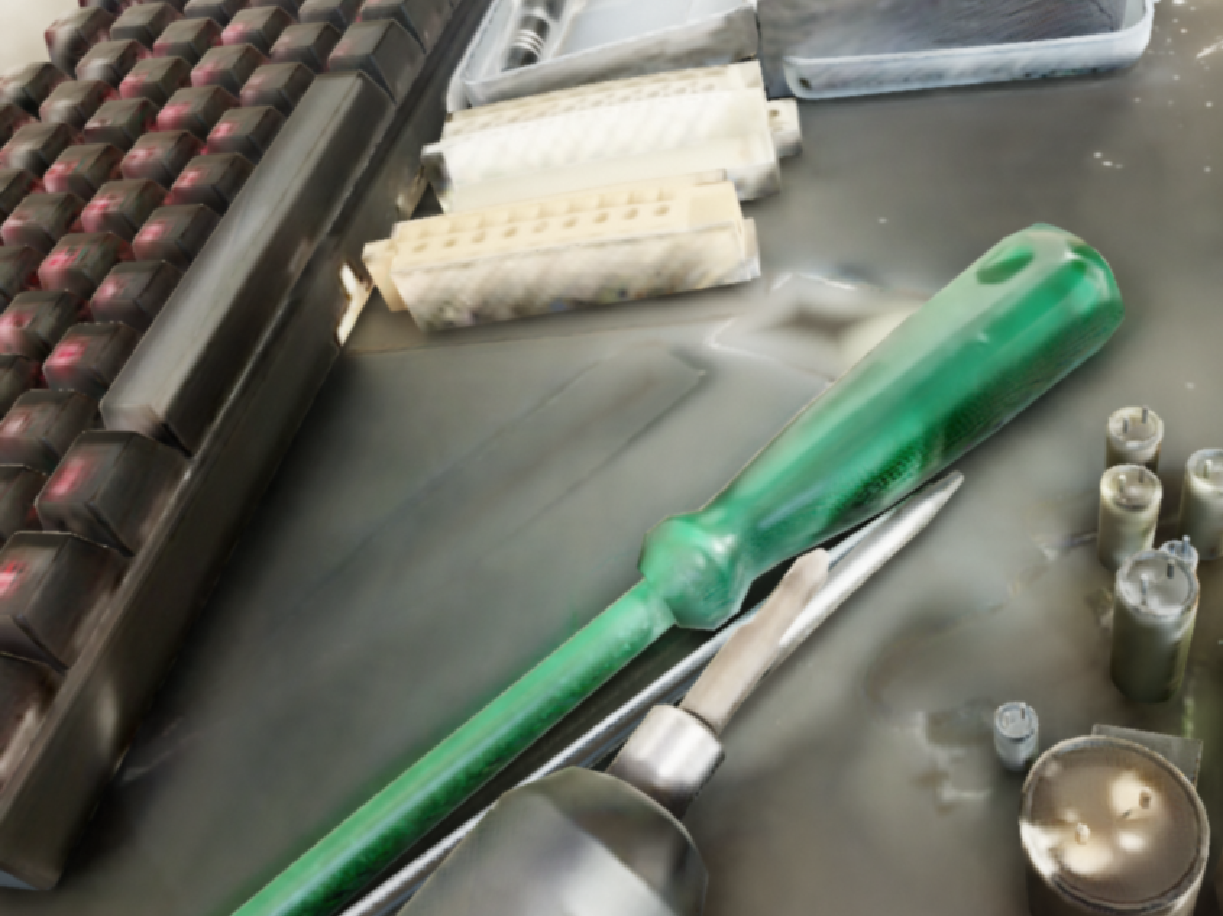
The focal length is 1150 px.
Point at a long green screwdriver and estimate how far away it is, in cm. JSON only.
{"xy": [1006, 327], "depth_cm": 20.3}
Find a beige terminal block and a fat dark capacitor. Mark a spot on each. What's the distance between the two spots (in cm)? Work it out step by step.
Beige terminal block: at (530, 233), depth ≈ 25.5 cm
Fat dark capacitor: at (1100, 824), depth ≈ 14.0 cm
Gap across the image ≈ 13.2 cm
Depth gap = 25.5 − 14.0 = 11.5 cm
Total distance = √(gap across the image² + depth gap²) = √(13.2² + 11.5²) = 17.5 cm
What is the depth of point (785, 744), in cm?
18.5
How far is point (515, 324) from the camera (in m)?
0.265
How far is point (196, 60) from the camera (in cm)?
31.2
